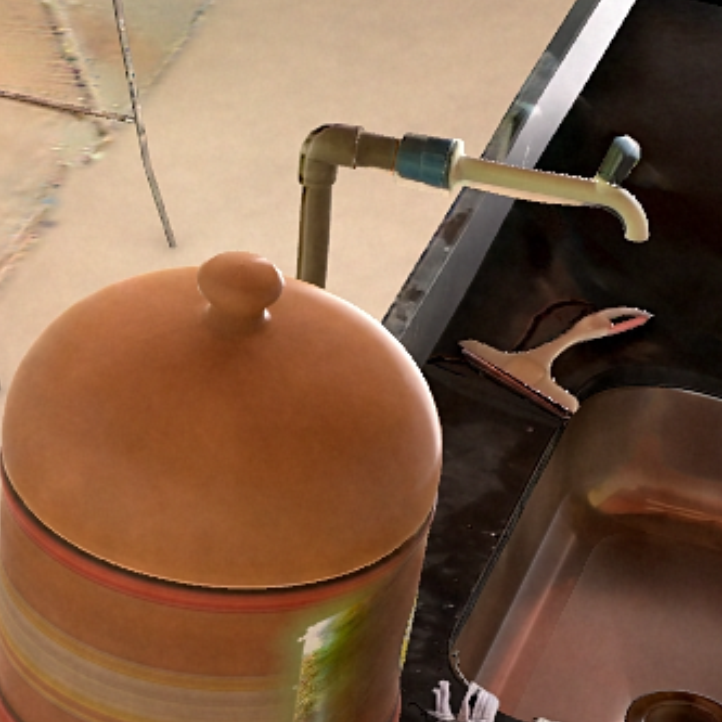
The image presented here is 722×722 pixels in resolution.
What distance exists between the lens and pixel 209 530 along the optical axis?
2224mm

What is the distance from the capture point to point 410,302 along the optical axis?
3278mm

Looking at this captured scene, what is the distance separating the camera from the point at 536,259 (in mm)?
3510

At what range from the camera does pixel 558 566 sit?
132.52 inches

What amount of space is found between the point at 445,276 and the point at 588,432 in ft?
0.57

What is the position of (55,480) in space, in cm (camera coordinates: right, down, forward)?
(-15.7, 6.1, 225.3)

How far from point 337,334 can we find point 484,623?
932mm

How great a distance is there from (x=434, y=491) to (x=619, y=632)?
3.380 ft

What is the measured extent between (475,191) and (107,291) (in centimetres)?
112.5

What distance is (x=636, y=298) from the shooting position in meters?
3.48

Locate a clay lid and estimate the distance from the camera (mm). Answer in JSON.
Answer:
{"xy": [152, 443], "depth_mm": 2230}

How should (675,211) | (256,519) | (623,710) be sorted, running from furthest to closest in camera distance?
(675,211) → (623,710) → (256,519)

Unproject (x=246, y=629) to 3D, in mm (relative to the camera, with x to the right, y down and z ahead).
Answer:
(-59, 138, 2257)

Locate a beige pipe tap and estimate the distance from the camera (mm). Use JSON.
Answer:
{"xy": [413, 159], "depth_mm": 3093}

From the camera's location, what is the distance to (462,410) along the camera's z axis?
3.31 meters

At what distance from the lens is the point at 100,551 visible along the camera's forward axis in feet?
7.37

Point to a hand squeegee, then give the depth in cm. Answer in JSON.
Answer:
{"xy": [540, 371], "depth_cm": 334.5}

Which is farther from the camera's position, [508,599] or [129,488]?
[508,599]

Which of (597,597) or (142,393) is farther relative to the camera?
(597,597)

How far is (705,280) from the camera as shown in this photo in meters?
3.51
